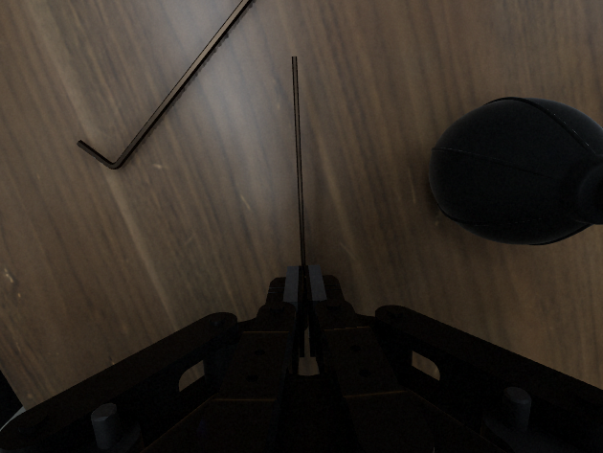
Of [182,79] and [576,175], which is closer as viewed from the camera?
[576,175]

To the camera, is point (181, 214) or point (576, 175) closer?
point (576, 175)

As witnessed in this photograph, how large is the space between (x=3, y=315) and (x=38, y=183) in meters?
0.082

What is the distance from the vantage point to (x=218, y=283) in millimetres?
194

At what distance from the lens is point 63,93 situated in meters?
0.167

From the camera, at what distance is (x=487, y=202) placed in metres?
0.113

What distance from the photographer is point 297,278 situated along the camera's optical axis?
0.140m

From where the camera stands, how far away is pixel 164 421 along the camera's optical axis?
0.089 metres

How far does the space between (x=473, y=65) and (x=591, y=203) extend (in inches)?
4.05

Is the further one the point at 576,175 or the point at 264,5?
the point at 264,5

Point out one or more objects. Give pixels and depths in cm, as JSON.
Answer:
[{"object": "black bulb", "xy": [539, 186], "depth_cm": 9.9}, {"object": "thin hex key", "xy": [295, 79], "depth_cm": 13.6}]

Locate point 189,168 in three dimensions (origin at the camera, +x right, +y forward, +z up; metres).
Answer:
(-0.056, 0.177, 0.029)

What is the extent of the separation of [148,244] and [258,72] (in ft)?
0.343

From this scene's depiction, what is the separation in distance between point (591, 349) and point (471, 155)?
176 mm

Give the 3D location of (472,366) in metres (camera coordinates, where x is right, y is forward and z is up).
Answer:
(0.040, 0.084, -0.033)

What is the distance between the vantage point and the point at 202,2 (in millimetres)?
158

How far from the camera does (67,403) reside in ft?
0.251

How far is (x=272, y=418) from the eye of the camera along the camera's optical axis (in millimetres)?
63
